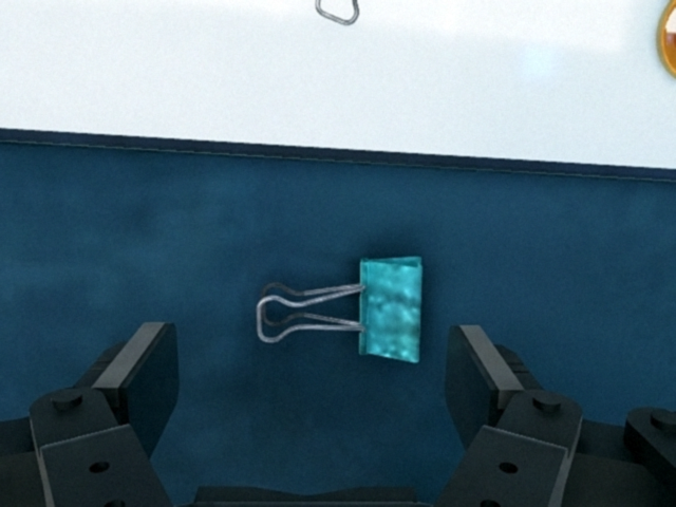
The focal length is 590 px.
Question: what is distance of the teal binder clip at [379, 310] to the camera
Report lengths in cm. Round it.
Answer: Approximately 19 cm.

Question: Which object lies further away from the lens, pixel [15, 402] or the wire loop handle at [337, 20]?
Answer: Pixel [15, 402].

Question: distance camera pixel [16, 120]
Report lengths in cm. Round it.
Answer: Approximately 18 cm.

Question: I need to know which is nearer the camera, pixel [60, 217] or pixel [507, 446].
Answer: Pixel [507, 446].

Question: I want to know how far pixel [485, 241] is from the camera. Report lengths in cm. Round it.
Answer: Approximately 20 cm.

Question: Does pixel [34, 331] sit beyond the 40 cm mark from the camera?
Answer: No.

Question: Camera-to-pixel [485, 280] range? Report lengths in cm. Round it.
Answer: Approximately 20 cm.

